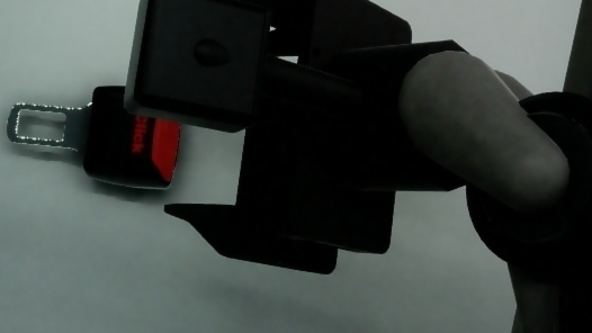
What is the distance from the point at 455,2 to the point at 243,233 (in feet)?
0.809

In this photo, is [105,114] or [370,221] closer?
[370,221]

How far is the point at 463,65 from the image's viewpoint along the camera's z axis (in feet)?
1.055

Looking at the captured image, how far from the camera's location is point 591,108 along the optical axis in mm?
288

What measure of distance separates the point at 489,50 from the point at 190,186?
18.9 cm

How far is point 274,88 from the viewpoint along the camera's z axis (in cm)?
32.3

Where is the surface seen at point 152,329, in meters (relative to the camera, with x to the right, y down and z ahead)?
(-0.075, 0.085, 0.503)

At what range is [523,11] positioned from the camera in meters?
0.552

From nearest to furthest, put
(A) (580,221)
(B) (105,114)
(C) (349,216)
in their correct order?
(A) (580,221), (C) (349,216), (B) (105,114)

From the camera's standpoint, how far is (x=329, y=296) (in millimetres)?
516

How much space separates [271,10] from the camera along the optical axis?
0.387 meters

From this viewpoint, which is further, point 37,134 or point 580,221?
point 37,134

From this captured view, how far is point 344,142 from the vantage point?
0.352m

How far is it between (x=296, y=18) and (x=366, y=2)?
0.031m

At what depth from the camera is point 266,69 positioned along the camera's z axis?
0.318 m

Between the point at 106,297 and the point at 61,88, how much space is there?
11.5cm

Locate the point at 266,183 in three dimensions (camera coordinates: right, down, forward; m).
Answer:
(-0.011, 0.007, 0.366)
